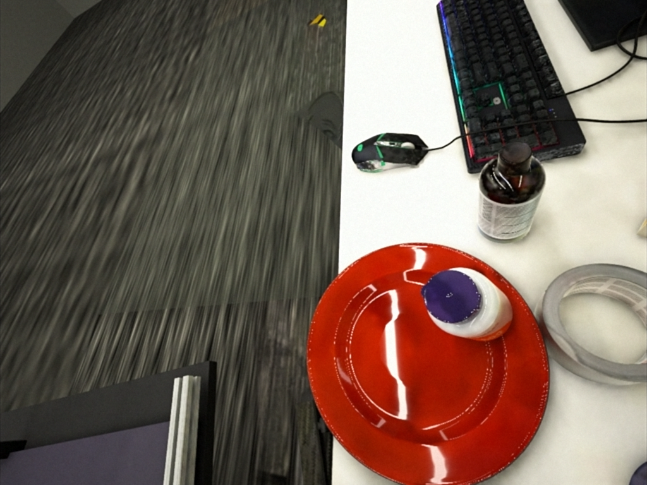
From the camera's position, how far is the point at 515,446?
0.895 feet

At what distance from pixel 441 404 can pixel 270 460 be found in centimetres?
99.4

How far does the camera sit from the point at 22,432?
544mm

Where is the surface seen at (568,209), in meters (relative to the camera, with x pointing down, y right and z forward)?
(-0.040, 0.294, 0.364)

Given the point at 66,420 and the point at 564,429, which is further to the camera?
the point at 66,420

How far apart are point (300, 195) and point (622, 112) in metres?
1.295

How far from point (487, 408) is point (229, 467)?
3.791ft

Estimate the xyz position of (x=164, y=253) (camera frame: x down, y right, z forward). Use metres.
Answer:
(0.066, -0.948, 1.811)

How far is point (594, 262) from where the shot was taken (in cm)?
33.0

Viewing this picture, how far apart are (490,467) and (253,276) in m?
1.283

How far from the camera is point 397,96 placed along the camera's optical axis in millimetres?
567

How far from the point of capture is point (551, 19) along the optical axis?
1.653 ft

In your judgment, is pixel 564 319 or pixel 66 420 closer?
pixel 564 319

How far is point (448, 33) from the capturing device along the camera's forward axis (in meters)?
0.556

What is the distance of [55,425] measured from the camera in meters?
0.521

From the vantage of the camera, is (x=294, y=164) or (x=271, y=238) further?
(x=294, y=164)

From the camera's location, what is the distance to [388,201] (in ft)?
1.542
